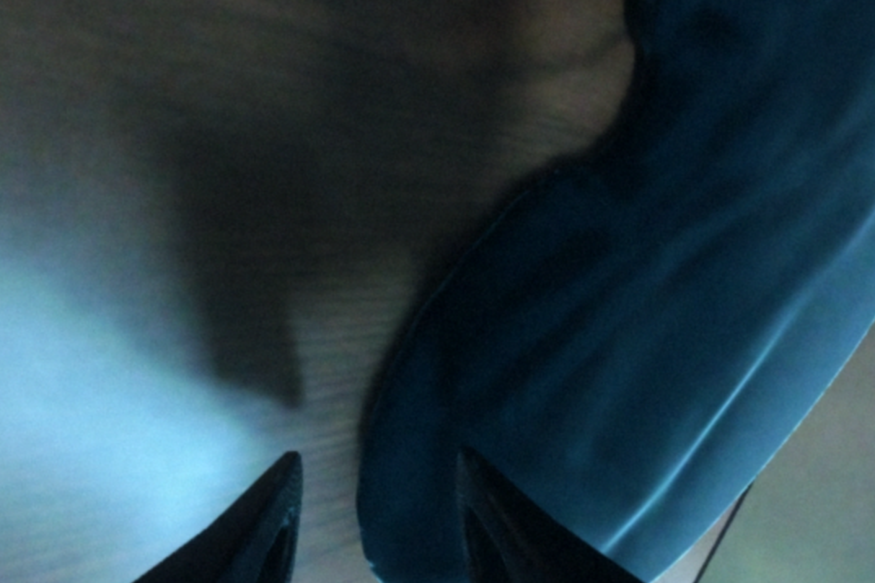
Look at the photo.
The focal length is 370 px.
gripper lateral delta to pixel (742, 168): Right by 12.4 cm
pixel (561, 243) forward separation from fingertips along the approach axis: 3.4 cm
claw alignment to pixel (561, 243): Right by 5.6 cm and up by 5.2 cm
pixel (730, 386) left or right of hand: Right
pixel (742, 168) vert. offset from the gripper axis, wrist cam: Up by 7.3 cm
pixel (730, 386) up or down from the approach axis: Down
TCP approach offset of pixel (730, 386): 6.4 cm
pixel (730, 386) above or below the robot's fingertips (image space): Above
